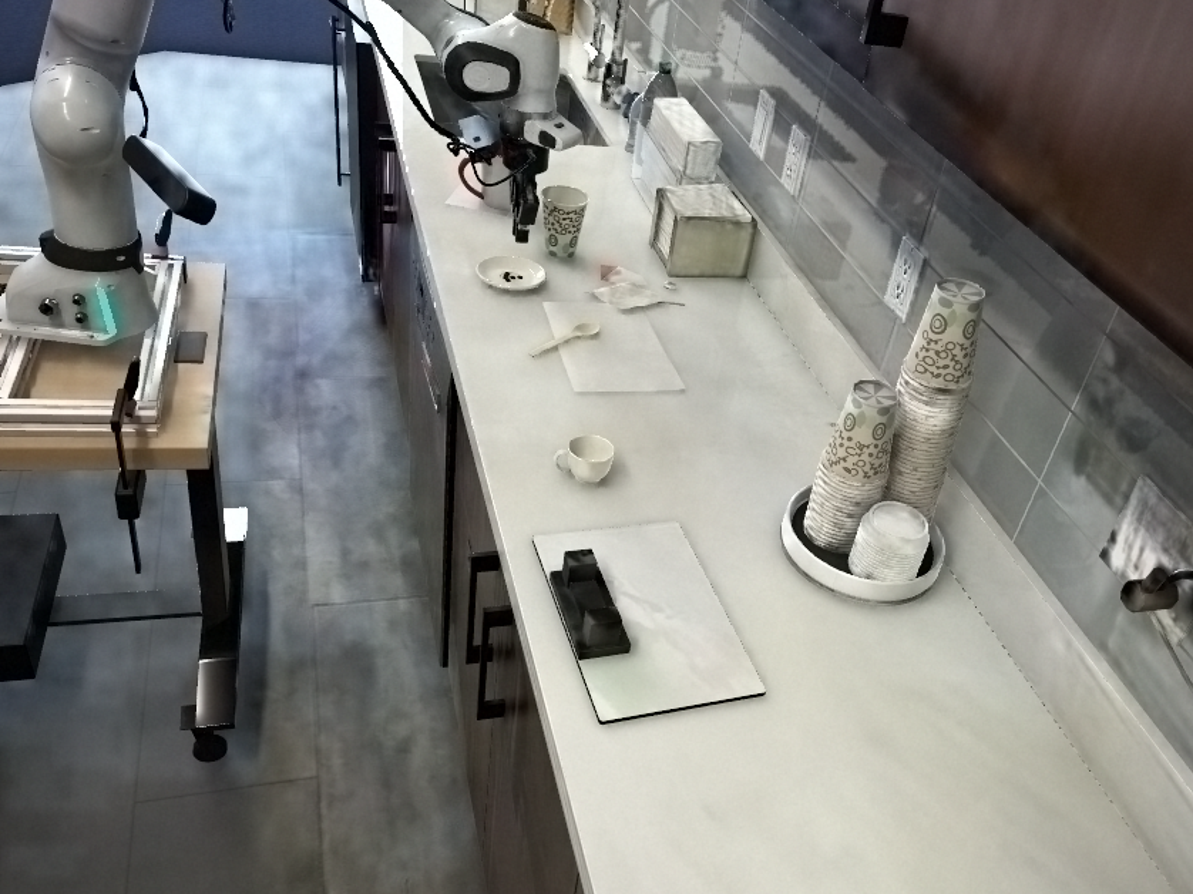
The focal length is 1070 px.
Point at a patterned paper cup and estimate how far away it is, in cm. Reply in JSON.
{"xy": [573, 201], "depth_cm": 197.7}
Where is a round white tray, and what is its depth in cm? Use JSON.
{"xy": [823, 564], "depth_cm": 136.0}
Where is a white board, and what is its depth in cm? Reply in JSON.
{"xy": [654, 681], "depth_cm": 119.3}
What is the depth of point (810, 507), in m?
1.413
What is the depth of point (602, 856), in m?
1.015
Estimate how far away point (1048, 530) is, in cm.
128.8
